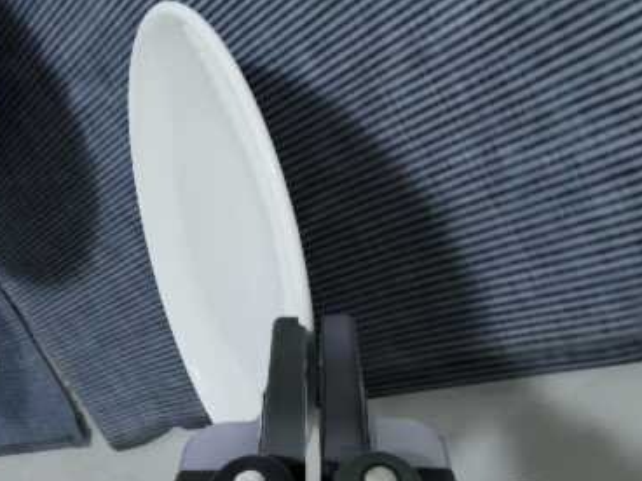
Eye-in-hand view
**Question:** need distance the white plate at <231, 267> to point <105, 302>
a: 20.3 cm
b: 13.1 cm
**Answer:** b

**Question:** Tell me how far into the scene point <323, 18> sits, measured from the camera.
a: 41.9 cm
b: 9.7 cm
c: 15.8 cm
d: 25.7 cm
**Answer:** c

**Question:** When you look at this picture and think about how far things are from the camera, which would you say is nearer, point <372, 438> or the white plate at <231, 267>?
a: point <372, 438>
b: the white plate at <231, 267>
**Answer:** a

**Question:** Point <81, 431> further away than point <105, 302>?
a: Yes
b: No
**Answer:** a

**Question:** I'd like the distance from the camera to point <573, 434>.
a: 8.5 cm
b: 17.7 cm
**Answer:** b

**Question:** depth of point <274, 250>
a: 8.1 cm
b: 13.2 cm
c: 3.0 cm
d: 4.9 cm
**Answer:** b

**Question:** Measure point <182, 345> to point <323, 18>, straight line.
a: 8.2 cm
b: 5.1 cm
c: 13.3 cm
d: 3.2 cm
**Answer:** c

